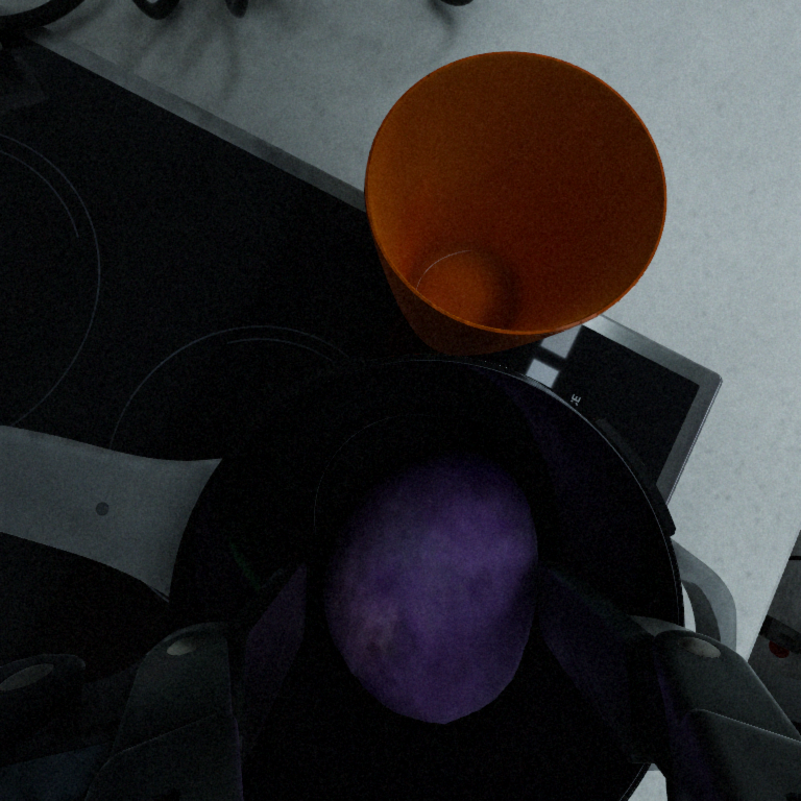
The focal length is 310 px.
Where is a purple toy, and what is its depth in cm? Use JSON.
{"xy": [438, 630], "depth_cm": 8.0}
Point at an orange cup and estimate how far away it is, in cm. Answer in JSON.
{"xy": [513, 205], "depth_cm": 12.3}
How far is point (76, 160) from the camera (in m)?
0.162
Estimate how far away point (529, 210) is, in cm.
12.1
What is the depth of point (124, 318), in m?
0.155
